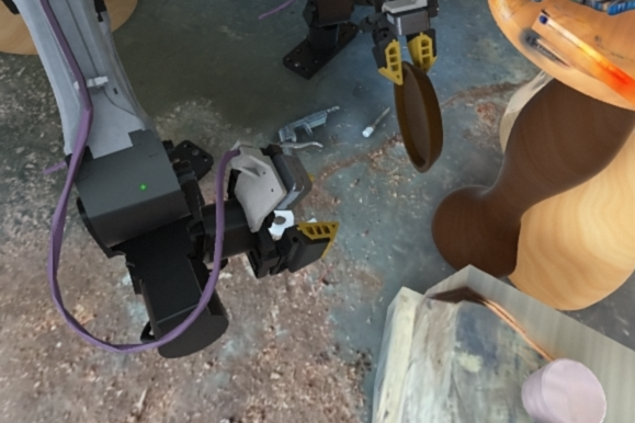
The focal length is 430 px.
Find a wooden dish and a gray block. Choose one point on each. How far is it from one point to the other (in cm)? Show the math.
Wooden dish: pixel (416, 105), depth ≈ 63.0 cm
Gray block: pixel (468, 333), depth ≈ 46.4 cm
Gap in the image plane ≈ 26.7 cm
Depth gap = 63.0 - 46.4 = 16.6 cm
Distance = sqrt(gap in the image plane^2 + depth gap^2) = sqrt(26.7^2 + 16.6^2) = 31.4 cm
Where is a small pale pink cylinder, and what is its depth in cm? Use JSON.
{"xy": [563, 389], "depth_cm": 39.3}
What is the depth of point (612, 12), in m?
0.31
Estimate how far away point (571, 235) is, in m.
0.62
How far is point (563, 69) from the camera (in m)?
0.34
